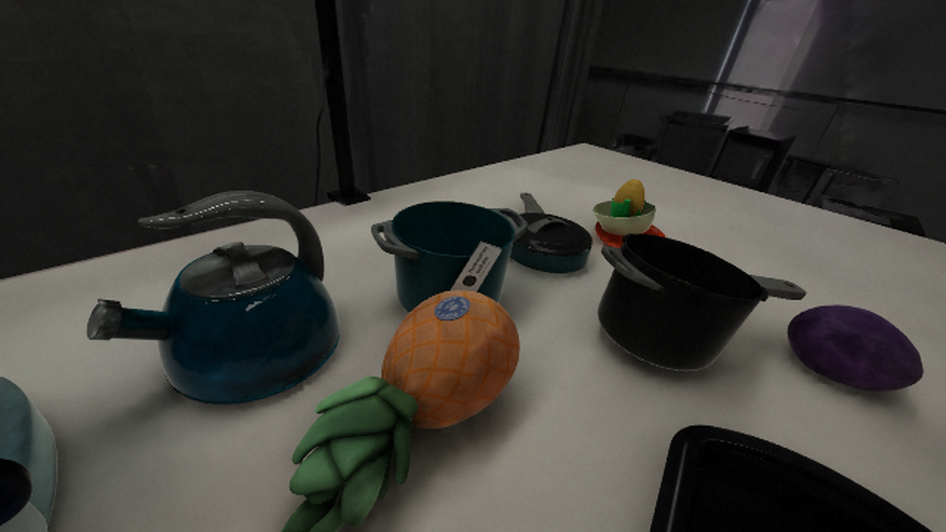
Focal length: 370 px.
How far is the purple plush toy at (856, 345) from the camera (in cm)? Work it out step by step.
Physical size ≈ 6.9 cm
Edge pixels: (844, 384), (868, 310)
Size in pixels = √((868 - 844)² + (384 - 310)²) = 78 px
Depth = focal length × physical size / size in pixels = 370 × 6.9 / 78 = 32.7 cm
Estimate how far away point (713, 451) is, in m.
0.24
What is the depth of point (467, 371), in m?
0.22
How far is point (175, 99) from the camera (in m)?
0.71
